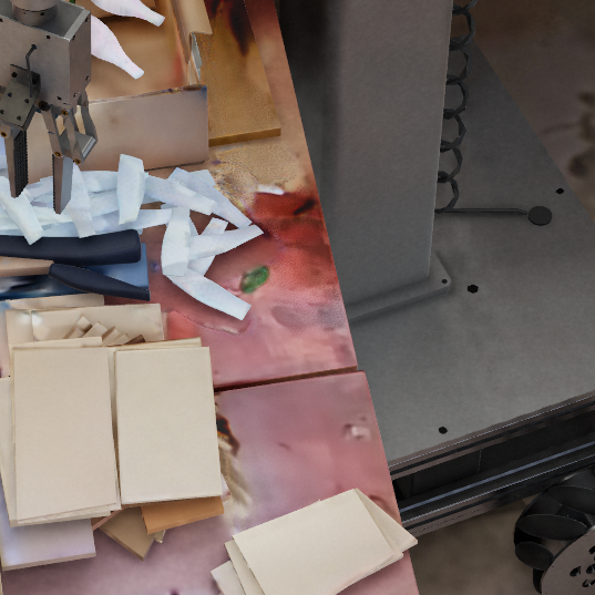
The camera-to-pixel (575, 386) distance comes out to 9 ft.
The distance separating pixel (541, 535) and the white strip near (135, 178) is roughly 3 ft.
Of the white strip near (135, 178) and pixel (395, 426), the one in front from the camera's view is the white strip near (135, 178).
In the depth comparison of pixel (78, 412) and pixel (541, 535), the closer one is pixel (78, 412).
